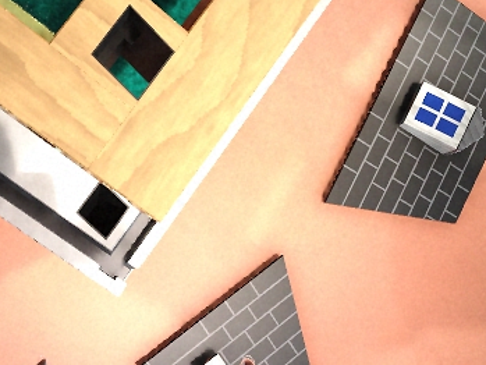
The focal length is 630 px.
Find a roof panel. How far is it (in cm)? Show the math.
Position in the image: (425, 163)
Edge pixels: (389, 213), (484, 20)
Apparent size = sqrt((484 - 389)^2 + (213 - 20)^2) = 215 px
True size ≈ 10.6 cm
Depth = focal length * true size / apparent size = 630 * 10.6 / 215 = 31.1 cm
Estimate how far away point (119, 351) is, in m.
0.268
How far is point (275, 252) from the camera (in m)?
0.287
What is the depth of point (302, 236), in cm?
29.1
